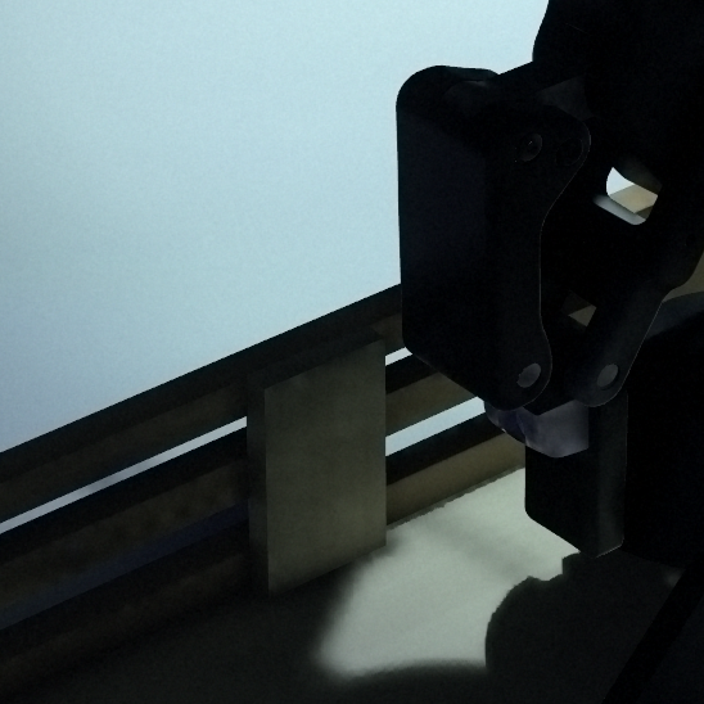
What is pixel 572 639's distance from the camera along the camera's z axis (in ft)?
2.788

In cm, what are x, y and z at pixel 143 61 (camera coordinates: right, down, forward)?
(-5.0, -7.0, 105.2)

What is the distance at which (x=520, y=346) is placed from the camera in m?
0.763

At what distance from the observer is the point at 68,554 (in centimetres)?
82.8

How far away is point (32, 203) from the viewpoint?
0.996 metres

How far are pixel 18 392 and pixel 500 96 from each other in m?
0.211

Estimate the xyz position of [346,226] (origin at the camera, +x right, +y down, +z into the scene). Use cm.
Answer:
(-0.1, -2.8, 98.6)

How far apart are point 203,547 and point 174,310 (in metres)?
0.108

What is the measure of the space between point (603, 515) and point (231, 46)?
0.287m

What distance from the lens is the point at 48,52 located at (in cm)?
105.7

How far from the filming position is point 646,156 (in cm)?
76.8

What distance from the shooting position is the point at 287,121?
102.7 centimetres

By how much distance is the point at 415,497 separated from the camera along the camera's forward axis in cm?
88.5

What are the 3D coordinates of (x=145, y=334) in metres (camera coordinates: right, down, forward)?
(-0.045, -0.004, 0.948)

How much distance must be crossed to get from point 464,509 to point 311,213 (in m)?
0.125

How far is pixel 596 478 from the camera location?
79.7cm

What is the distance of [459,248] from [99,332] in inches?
8.14

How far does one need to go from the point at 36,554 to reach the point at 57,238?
0.565 feet
